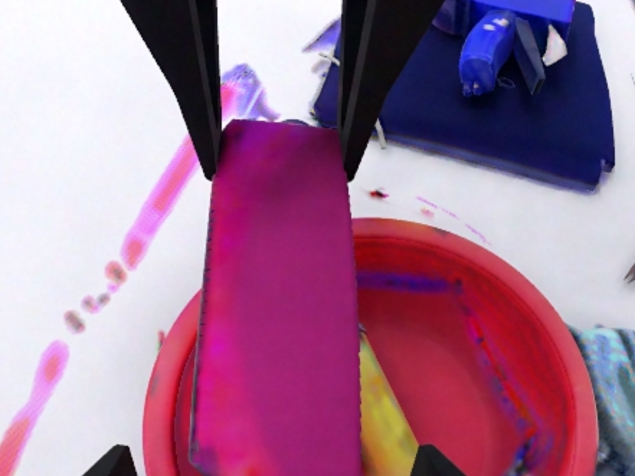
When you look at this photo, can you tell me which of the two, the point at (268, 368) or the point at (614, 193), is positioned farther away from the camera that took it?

I think the point at (614, 193).

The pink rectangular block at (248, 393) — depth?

0.100 m from the camera.

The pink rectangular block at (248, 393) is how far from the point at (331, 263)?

0.039 m

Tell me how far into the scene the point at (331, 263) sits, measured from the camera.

0.122 m from the camera.

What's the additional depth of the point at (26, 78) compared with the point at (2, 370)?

Depth difference is 0.147 m.

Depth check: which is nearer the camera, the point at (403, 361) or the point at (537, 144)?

the point at (403, 361)

